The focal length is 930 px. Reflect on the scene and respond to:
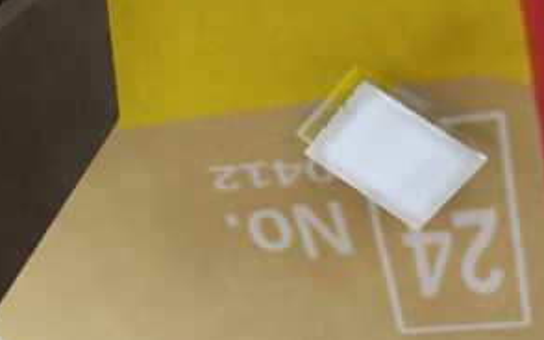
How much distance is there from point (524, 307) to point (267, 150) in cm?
5.5

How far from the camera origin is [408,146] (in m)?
0.15

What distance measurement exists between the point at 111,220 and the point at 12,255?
91 mm

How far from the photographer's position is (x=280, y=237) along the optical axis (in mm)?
165

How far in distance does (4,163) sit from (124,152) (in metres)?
0.08

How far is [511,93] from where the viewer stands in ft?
0.47

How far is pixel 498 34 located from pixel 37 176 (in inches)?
3.09

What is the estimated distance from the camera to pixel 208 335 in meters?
0.18

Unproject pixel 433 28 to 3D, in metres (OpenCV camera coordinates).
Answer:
(0.024, -0.021, 0.138)

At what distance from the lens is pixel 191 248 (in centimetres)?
17.0

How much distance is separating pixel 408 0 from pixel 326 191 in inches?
1.46

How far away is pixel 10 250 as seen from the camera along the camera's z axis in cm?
7.8

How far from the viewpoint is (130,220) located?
0.17m

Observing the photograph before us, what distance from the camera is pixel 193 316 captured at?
180mm

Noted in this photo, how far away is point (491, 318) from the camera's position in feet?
0.55

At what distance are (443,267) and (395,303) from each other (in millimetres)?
13

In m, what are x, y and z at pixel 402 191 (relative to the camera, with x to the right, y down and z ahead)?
(0.021, 0.003, 0.150)

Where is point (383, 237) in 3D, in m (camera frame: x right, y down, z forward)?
(0.019, 0.012, 0.161)
